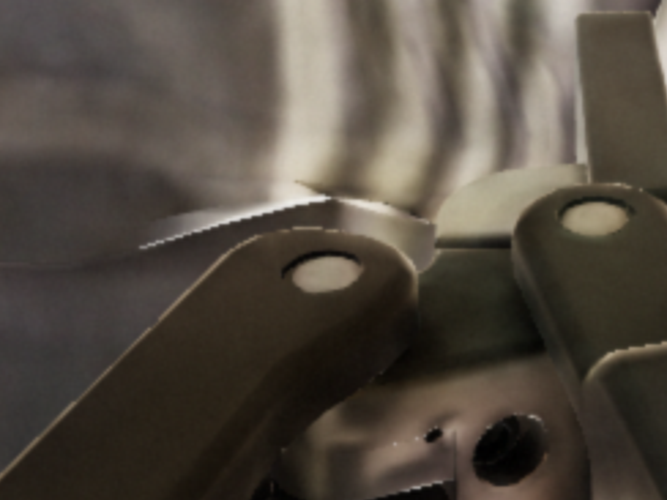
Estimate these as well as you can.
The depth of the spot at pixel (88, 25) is 24.9 centimeters.
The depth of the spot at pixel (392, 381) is 11.9 centimeters.
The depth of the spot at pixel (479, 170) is 23.5 centimeters.
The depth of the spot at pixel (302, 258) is 12.2 centimeters.
